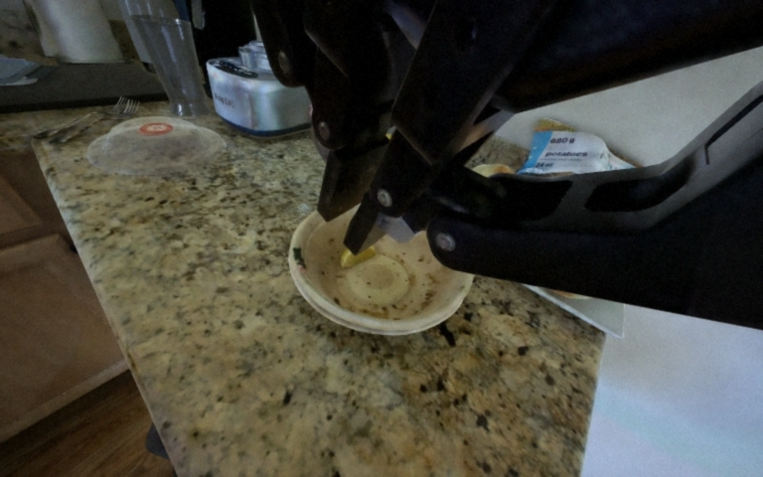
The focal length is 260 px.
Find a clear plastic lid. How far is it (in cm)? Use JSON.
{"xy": [195, 149], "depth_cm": 49.0}
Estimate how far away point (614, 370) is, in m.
0.61
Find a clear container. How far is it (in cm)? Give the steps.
Location: (178, 76)
Edge pixels: (155, 70), (195, 52)
Size in the image = √((195 − 155)² + (70 − 52)²) = 44 px
Real size ≈ 9.5 cm
Distance = focal length × real size ÷ size in the image = 260 × 9.5 ÷ 44 = 56.1 cm
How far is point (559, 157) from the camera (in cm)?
42.8
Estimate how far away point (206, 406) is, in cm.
21.7
